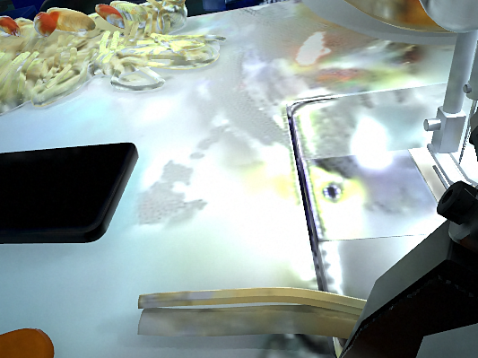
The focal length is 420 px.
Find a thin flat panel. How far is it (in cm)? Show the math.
Pixel: (394, 208)
Edge pixels: (310, 202), (429, 190)
Size in the image = √((429 - 310)² + (202 - 190)²) = 120 px
Real size ≈ 5.4 cm
Depth = focal length · real size / size in the image = 420 · 5.4 / 120 = 18.9 cm
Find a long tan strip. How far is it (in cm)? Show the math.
Pixel: (327, 309)
Edge pixels: (251, 334), (252, 287)
Size in the image = √((252 - 251)² + (334 - 287)²) = 47 px
Real size ≈ 1.7 cm
Depth = focal length · real size / size in the image = 420 · 1.7 / 47 = 15.2 cm
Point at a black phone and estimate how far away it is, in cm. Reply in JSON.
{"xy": [1, 188], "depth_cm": 23.9}
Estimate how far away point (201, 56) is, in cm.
35.1
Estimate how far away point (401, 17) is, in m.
0.29
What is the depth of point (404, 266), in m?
0.07
